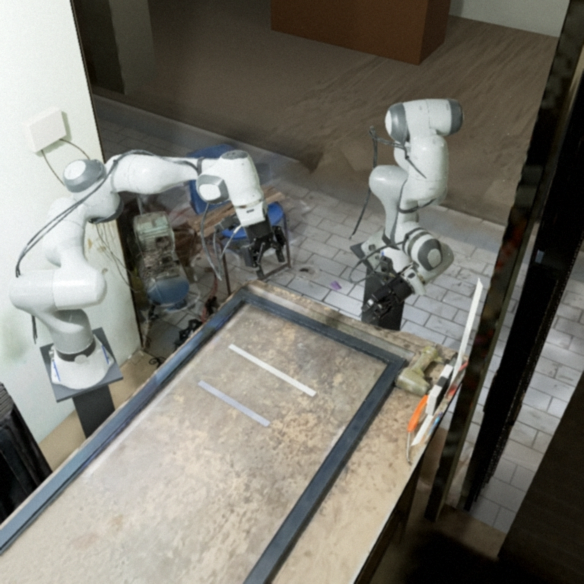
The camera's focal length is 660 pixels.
Pixel <93, 293> lies at roughly 174 cm from the camera.
Checking the white wall box at pixel <49, 129> against the blue chair at pixel <276, 214>, the farther from the camera turns out to be the blue chair.
Ranking the machine at pixel <156, 237> and pixel <46, 74> by depth, the farther comes out as the machine at pixel <156, 237>.
The vector from the white wall box at pixel <49, 129> to pixel <45, 357> has a length of 75 cm.
Relative to the camera, pixel <354, 342> is deeper than the rectangular tabletop at pixel <176, 503> by 41 cm.
The distance from the camera to pixel <425, 493> is 261 cm.
The distance of the blue chair at pixel <276, 214> from pixel <93, 293> is about 177 cm.
